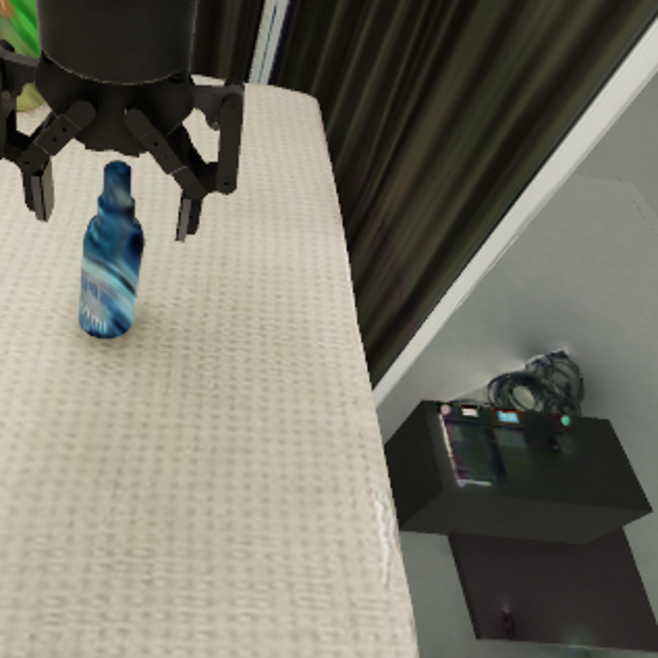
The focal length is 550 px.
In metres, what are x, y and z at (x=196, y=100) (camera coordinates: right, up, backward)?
(-0.074, 0.121, -0.277)

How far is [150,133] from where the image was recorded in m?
0.274

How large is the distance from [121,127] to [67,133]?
0.095ft

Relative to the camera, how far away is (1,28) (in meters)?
0.444

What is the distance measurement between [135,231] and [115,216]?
0.020 m

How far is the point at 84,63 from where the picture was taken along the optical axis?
0.223m

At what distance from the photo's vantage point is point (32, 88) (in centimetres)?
50.3

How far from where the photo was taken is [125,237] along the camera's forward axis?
0.331 metres

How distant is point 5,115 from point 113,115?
60 mm

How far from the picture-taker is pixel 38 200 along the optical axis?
0.303 meters

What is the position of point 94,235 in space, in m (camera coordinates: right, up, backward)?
(-0.155, 0.062, -0.328)

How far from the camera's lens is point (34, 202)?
0.303 meters

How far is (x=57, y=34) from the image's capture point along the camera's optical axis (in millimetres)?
217

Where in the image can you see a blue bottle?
[111, 289]
